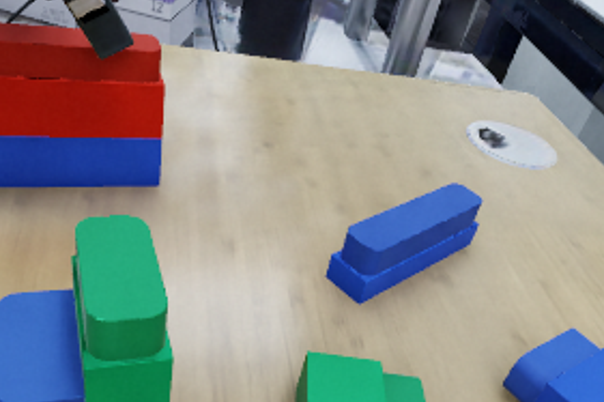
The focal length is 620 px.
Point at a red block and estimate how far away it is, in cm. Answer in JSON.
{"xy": [11, 69], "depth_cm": 36.0}
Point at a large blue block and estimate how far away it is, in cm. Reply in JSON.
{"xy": [54, 170], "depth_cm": 40.9}
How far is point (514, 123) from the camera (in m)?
0.665
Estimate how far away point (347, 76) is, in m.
0.671
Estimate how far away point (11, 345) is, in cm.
23.9
